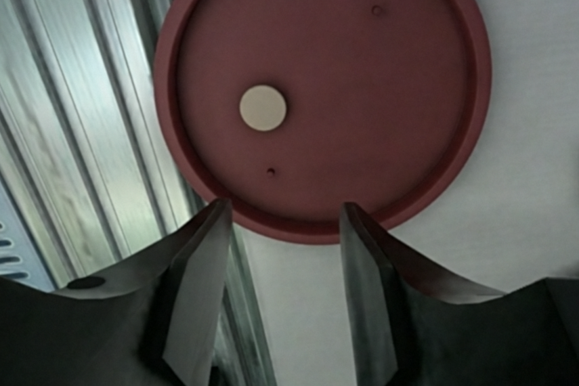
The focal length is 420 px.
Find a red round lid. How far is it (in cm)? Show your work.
Position in the image: (298, 70)
Edges: (158, 121), (486, 29)
Size in the image = √((486 - 158)² + (121 - 29)²) = 341 px
Actual size ≈ 14.3 cm
Depth = focal length × actual size / size in the image = 420 × 14.3 / 341 = 17.6 cm
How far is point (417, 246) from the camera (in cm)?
24.0
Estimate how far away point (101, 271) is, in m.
0.084
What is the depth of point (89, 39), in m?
0.184
